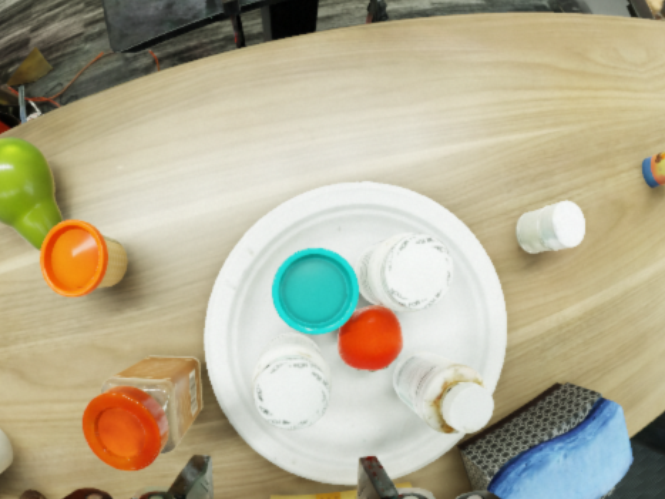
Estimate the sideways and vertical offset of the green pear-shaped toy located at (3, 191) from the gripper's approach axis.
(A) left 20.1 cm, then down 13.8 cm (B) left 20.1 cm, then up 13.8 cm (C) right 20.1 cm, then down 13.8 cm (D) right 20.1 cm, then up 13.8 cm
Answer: (B)
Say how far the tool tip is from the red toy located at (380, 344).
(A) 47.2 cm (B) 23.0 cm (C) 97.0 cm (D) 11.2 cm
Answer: (D)
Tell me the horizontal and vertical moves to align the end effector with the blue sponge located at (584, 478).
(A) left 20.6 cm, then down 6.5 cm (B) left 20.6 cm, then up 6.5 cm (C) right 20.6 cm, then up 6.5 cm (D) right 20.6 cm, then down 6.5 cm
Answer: (D)
